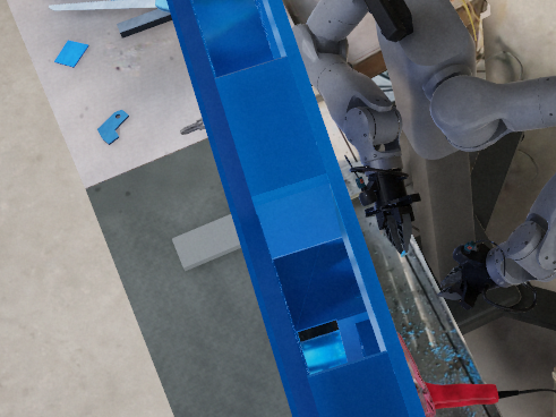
**Is the flat blue plastic tile at pixel 71,53 farther from the camera than the point at 409,82, or is it the other way around? Answer in JSON.**
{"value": "flat blue plastic tile at pixel 71,53"}

**Please determine how far apart the point at 359,141 and the grey board at pixel 200,241 are. Answer in cm. Answer in JSON.**
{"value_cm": 48}

**Given the blue handled hand saw at pixel 104,5 and the blue plastic pallet at pixel 245,65, return the one closer to the camera. Answer in JSON.**
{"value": "blue plastic pallet"}

**In this picture, how far from the camera is the grey board at pixel 200,241? Answer in cm. Answer in JSON.**
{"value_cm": 344}

**I'm trying to tell which is farther from the camera, the point at 313,138 or the point at 359,141. Answer in JSON.**
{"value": "point at 359,141"}

**At what distance from the camera does the point at 350,96 appear? Answer in cm. Answer in JSON.**
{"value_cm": 320}

**The point at 325,248 is how far from the camera? Answer in cm. Answer in JSON.**
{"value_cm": 262}

**Let me know the depth of the point at 306,60. Answer in cm. Answer in JSON.**
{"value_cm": 336}

